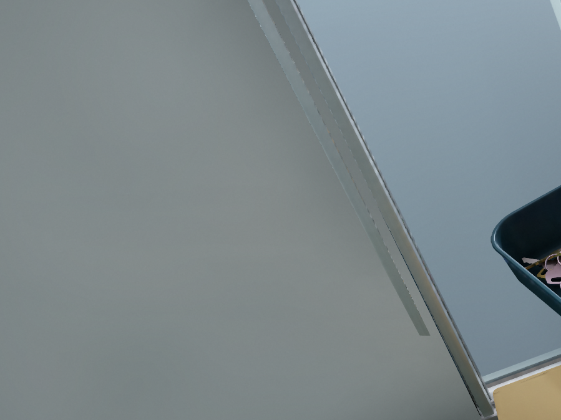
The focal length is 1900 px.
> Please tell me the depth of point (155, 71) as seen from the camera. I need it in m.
1.47
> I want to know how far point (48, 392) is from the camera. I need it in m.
1.63
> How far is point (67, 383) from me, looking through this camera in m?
1.63
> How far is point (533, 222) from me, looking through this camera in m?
1.80
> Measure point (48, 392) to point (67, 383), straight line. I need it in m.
0.02
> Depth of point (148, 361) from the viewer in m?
1.62
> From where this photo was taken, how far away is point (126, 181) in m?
1.52
